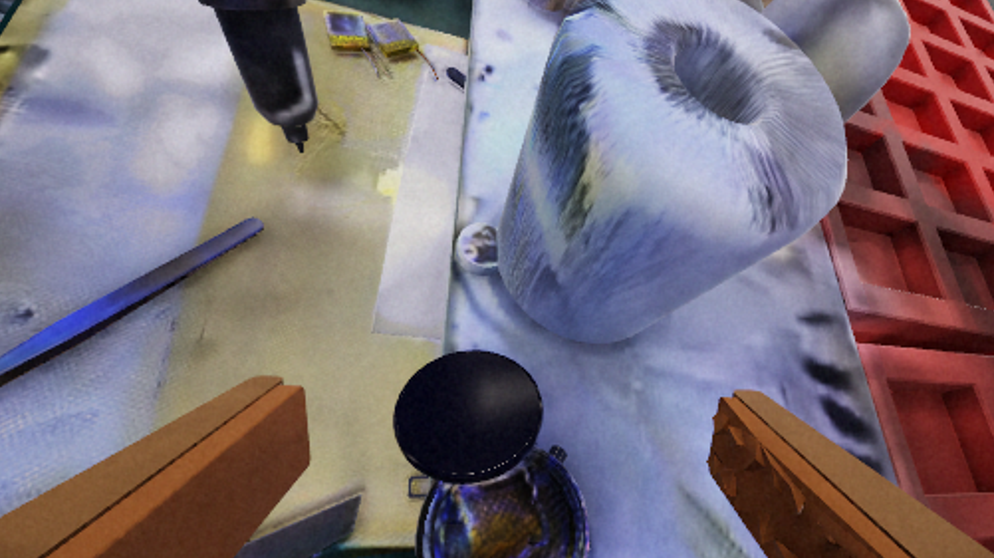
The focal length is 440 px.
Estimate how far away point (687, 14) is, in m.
0.103
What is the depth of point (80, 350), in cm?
17.9
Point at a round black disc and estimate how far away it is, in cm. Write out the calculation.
Location: (445, 416)
Edge pixels: (393, 417), (543, 417)
Apparent span = 543 - 393 = 150 px
True span ≈ 4.4 cm
Distance from the camera = focal length · true span / apparent span = 440 · 4.4 / 150 = 12.9 cm
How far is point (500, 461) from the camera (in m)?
0.119
